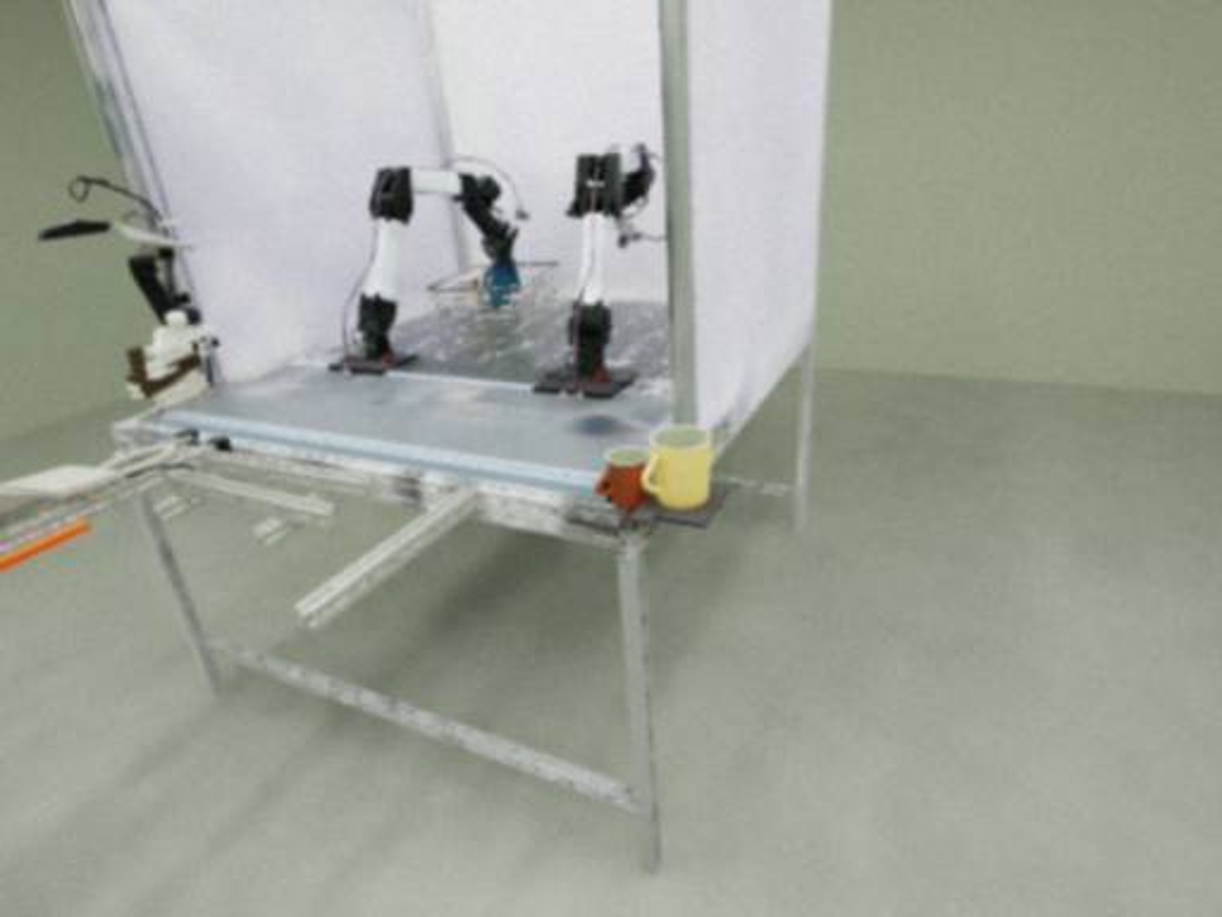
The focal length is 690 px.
**Judging by the image, how wide do you think the yellow mug at (674, 452) is?**
9 centimetres

**What depth would a depth sensor at the camera report for the orange-red mug at (621, 488)?**
97 centimetres

**How long is the yellow mug at (674, 452) from one end to the other?**
12 centimetres

**Say how far the yellow mug at (674, 452) is from the orange-red mug at (621, 488).**
10 centimetres

